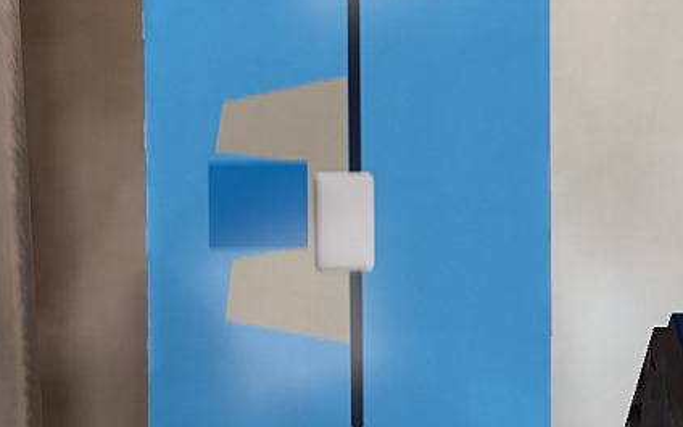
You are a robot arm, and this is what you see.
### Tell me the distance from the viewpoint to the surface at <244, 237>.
It's 17 cm away.

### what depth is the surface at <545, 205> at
17 cm.

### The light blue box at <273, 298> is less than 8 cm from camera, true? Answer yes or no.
no

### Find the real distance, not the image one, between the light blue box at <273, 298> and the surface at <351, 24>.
~4 cm

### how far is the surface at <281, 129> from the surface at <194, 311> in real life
About 3 cm, straight-line.

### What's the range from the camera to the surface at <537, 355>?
Estimated at 17 cm.

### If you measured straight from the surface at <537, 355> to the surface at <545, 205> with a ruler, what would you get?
roughly 2 cm

